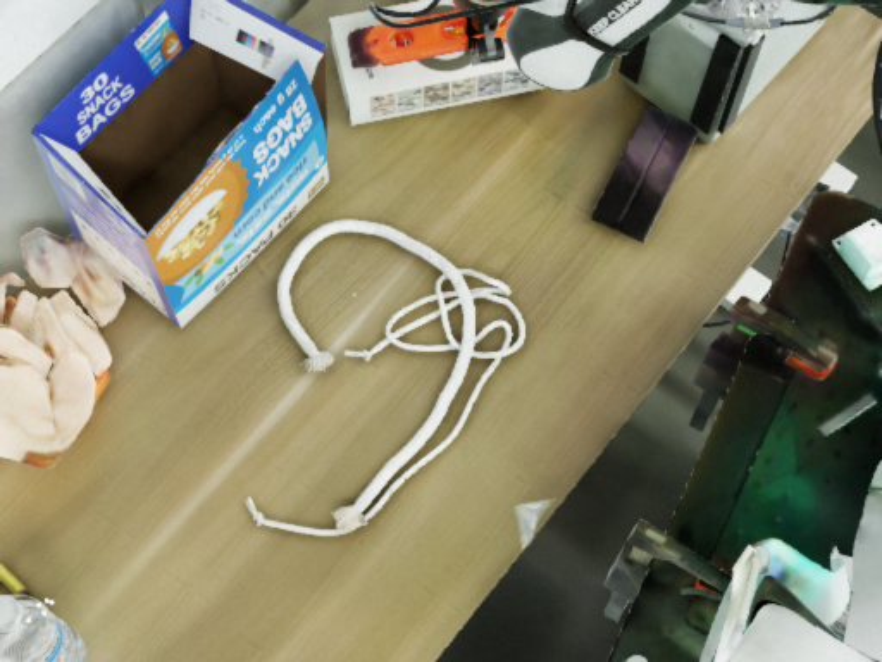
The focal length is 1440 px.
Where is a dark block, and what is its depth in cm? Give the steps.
Pixel: (665, 135)
Edges: (618, 160), (671, 186)
Size in pixels = sqrt((671 - 618)^2 + (186 - 160)^2) = 59 px
Real size: about 6.6 cm
Distance from the camera = focal length * real size / size in pixels = 1440 * 6.6 / 59 = 161.1 cm
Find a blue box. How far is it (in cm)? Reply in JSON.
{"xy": [250, 124], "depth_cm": 138.6}
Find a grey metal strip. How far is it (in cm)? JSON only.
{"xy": [865, 405], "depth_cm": 128.3}
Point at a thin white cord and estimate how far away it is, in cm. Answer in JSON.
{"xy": [416, 468], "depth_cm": 147.4}
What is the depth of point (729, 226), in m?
1.595
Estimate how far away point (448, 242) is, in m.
1.584
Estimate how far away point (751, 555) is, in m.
1.074
